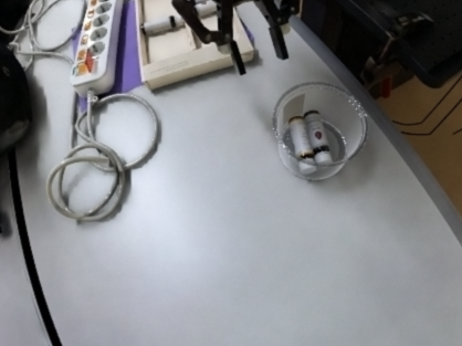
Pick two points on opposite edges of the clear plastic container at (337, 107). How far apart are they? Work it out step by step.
True size ~ 12.2 cm
Edge pixels: (309, 81), (333, 174)
Apparent size = sqrt((333 - 309)**2 + (174 - 81)**2) = 96 px
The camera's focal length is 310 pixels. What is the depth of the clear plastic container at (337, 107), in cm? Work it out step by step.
Depth = focal length * true size / apparent size = 310 * 12.2 / 96 = 39.4 cm
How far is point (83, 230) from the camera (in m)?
0.388
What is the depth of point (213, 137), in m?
0.442
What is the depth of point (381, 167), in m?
0.409
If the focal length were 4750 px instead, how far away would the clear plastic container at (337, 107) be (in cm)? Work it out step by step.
Depth = focal length * true size / apparent size = 4750 * 12.2 / 96 = 603.6 cm
